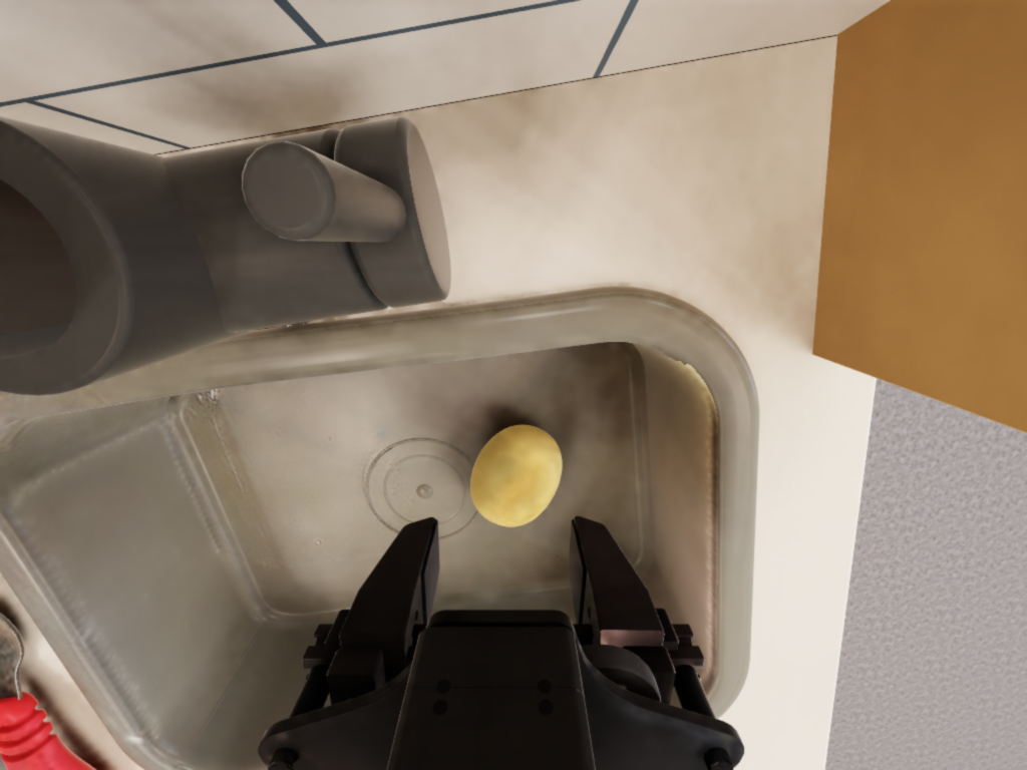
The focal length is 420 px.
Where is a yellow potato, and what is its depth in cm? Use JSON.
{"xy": [517, 471], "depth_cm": 16.6}
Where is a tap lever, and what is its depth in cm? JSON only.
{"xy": [299, 191], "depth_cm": 3.4}
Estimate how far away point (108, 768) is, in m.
0.175
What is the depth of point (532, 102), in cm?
9.9
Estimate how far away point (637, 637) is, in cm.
10.3
